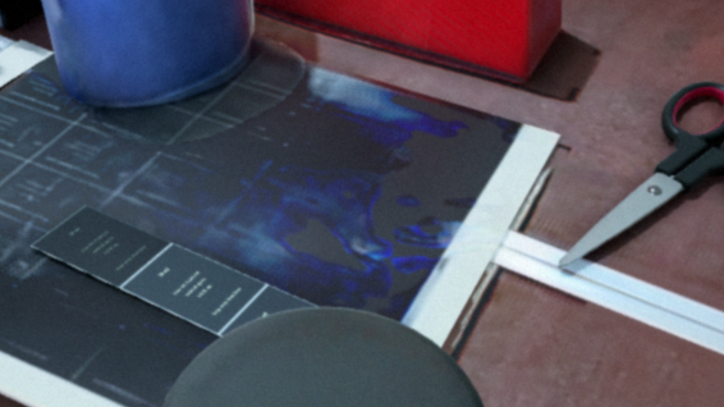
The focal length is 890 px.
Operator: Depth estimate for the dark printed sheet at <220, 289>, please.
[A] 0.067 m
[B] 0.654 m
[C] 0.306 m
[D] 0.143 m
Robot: C
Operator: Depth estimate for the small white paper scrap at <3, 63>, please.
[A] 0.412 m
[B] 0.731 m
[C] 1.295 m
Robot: A
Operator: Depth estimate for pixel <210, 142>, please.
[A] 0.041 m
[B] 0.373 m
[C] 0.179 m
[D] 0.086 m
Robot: B
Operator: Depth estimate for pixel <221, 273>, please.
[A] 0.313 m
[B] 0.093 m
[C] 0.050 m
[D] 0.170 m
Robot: A
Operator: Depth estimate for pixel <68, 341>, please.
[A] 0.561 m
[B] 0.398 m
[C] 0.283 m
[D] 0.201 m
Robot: C
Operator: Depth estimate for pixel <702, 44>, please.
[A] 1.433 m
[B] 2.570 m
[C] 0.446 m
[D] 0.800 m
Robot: C
